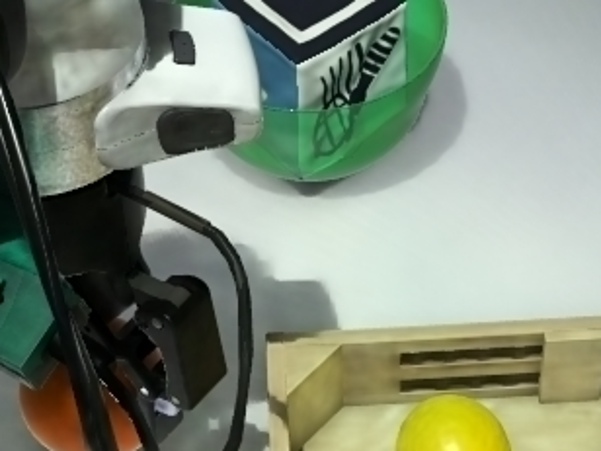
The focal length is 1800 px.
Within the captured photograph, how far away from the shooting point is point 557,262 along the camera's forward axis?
3.145 ft

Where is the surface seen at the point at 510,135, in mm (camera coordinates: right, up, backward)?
(120, 52, -1029)

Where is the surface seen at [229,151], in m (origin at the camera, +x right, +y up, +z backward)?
(-0.040, 0.042, -1.027)

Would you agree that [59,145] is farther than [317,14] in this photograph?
No

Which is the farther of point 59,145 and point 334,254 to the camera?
point 334,254

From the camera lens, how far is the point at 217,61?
0.721 metres

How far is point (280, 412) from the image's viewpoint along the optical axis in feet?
2.711

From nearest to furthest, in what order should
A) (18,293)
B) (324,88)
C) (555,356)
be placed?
(18,293) < (555,356) < (324,88)

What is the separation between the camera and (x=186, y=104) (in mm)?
701

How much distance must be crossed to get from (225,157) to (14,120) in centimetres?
51.5

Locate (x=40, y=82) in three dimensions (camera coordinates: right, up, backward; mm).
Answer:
(-96, 53, -668)

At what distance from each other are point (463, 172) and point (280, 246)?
0.381ft

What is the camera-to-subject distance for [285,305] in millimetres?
943

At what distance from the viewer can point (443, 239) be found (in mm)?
973

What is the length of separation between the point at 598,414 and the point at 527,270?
105mm

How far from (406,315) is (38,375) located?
31.0 cm

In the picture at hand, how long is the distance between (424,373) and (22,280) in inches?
10.51

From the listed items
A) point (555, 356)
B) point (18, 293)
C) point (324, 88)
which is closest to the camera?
point (18, 293)

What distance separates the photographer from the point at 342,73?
3.137 ft

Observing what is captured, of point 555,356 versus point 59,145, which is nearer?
point 59,145

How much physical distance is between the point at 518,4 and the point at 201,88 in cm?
44.9

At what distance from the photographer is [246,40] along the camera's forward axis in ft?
2.425

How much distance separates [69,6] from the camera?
2.126 ft
